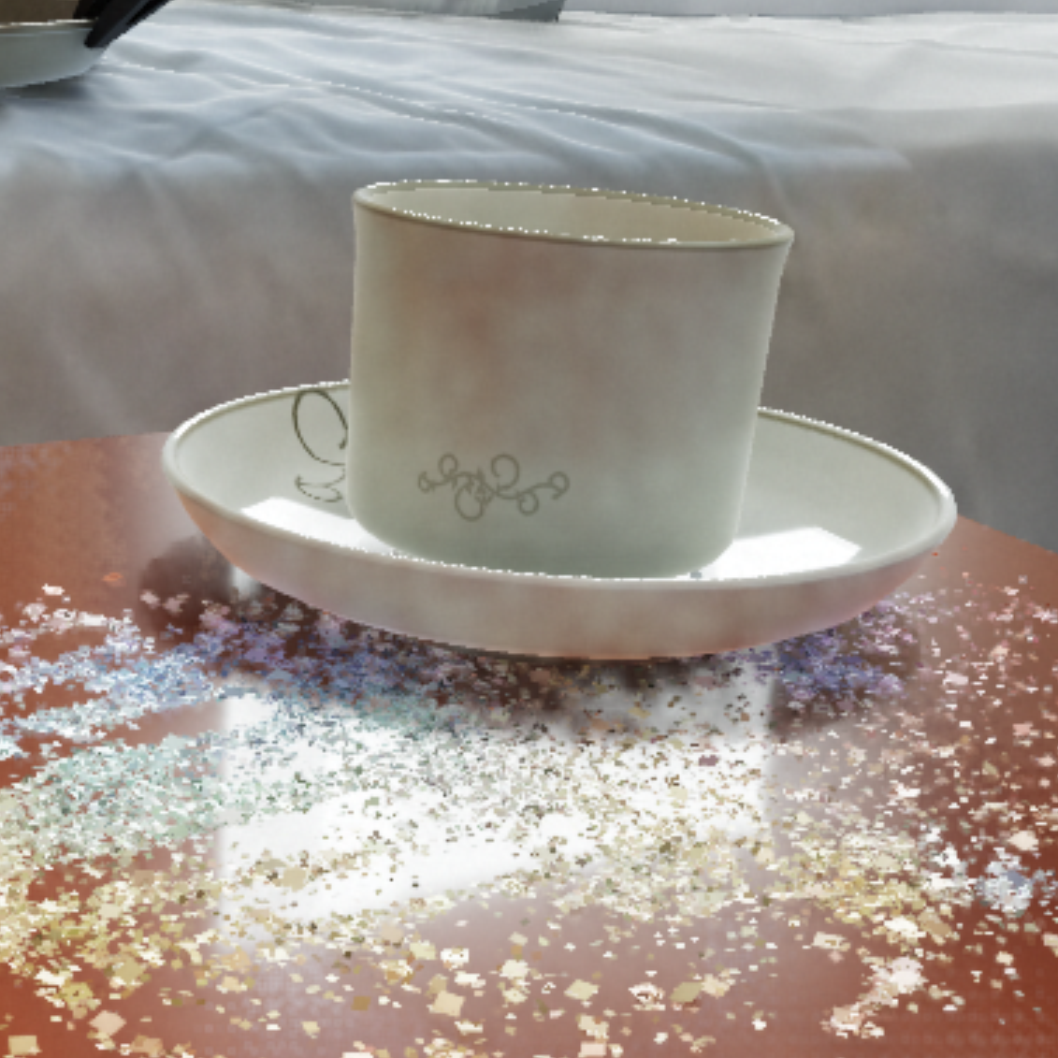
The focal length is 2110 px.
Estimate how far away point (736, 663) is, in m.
0.35
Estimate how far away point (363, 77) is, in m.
0.87
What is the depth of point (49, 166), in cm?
67.9
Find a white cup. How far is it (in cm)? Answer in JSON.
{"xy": [517, 366], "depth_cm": 32.4}
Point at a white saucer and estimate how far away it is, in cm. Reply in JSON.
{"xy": [801, 562], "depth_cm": 36.8}
